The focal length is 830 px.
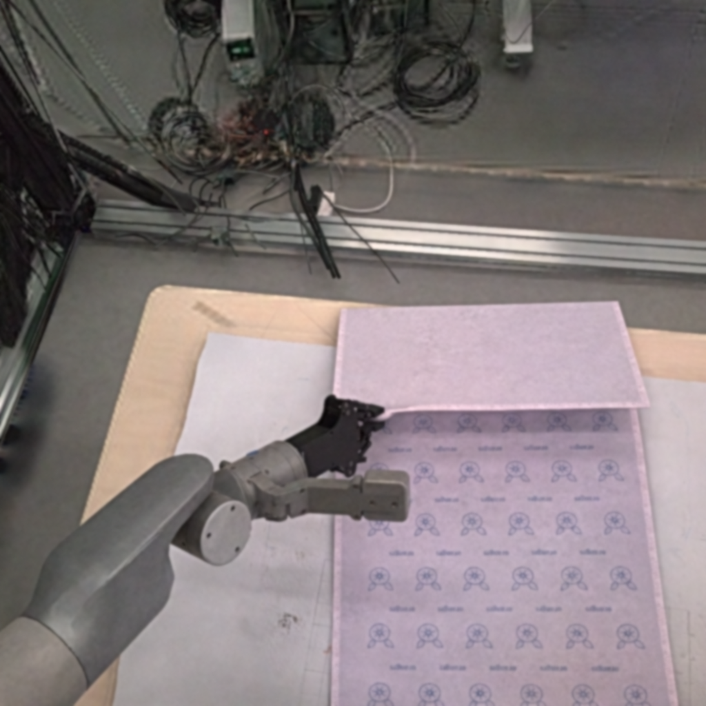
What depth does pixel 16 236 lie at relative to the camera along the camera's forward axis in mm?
1756

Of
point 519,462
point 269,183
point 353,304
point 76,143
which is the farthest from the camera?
point 269,183

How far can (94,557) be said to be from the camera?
0.631 metres

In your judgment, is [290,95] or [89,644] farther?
[290,95]

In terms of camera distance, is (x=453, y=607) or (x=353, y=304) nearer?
(x=453, y=607)

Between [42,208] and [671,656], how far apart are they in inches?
64.73

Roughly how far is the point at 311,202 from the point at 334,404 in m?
1.079

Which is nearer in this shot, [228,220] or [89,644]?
[89,644]

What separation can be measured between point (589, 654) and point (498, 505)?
178 mm

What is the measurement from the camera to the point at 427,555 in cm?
92.3

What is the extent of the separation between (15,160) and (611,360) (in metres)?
1.317

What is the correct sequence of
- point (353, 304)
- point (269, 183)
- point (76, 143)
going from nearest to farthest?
point (353, 304)
point (76, 143)
point (269, 183)

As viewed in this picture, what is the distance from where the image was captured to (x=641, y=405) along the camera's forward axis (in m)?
0.914

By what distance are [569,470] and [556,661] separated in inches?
8.13

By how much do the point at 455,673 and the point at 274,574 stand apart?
0.732ft

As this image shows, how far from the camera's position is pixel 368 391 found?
0.961 metres

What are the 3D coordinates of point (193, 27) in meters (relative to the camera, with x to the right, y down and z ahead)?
(-0.426, -0.867, 2.221)

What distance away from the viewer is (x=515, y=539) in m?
0.920

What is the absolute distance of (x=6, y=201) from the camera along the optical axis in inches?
68.14

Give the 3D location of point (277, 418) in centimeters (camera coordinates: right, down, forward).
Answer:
(-9.2, 8.0, 101.8)

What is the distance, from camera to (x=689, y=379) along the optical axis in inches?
39.80

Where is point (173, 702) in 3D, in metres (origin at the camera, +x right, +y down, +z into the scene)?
(-0.191, 0.373, 0.887)

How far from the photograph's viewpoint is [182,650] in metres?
0.909
